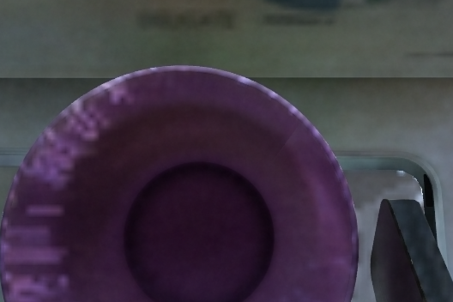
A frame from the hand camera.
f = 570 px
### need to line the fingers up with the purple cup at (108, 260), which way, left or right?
Left

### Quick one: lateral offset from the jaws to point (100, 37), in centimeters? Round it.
Left 3 centimeters

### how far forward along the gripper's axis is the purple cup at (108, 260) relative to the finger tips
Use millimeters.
31 millimeters

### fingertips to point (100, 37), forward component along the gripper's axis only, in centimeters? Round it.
8 centimeters

